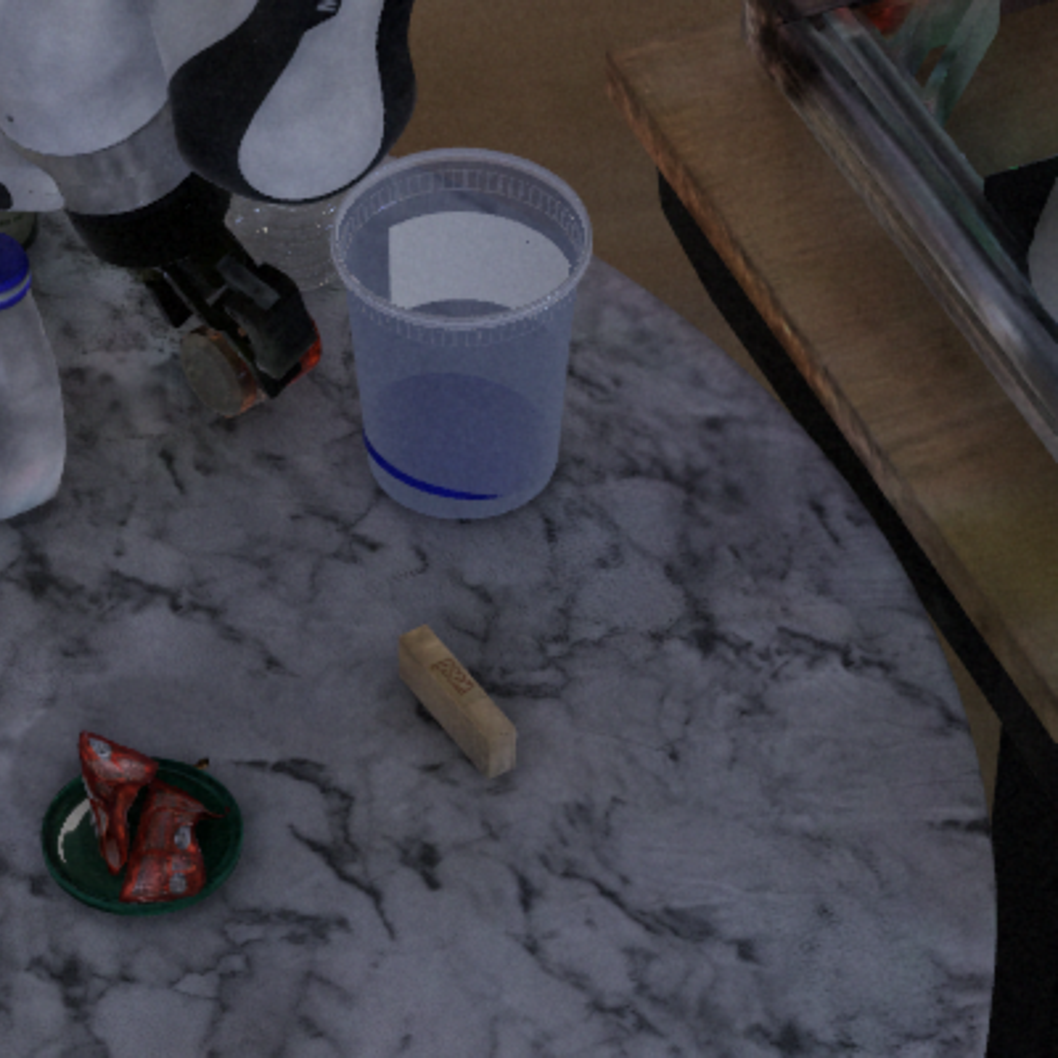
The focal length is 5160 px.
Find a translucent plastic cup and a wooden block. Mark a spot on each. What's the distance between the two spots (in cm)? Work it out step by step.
Translucent plastic cup: at (469, 276), depth ≈ 236.9 cm
Wooden block: at (474, 728), depth ≈ 223.0 cm
Offset across the image ≈ 20.2 cm
Depth offset = 236.9 - 223.0 = 13.9 cm
Straight-line distance = √(offset across the image² + depth offset²) = √(20.2² + 13.9²) = 24.5 cm
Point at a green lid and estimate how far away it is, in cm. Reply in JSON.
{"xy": [83, 879], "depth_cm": 220.4}
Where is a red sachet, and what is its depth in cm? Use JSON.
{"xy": [160, 850], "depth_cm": 219.9}
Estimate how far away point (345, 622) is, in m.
2.312
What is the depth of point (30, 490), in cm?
235.0
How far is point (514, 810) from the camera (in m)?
2.228
